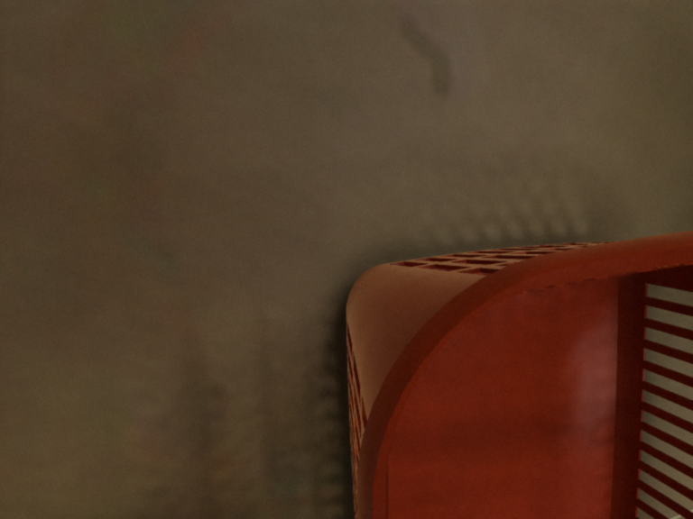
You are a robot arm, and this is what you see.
Relative to the camera, the red plastic basket at 479,395 sits at a depth of 205 mm.
Point 34,474 appears at a camera distance of 179 mm.
Point 661,112 is farther from the camera than point 203,274 by 27 mm.
In camera coordinates, point 163,452 has a depth of 187 mm.
The range from the camera to point 197,289 is 180 mm.
Seen from the camera, point 583,2 lies at a depth of 192 mm.
Point 281,507 appears at a camera distance of 201 mm.
The real-world distance between point 661,112 and the red plastic basket at 479,395 is approximately 138 mm.
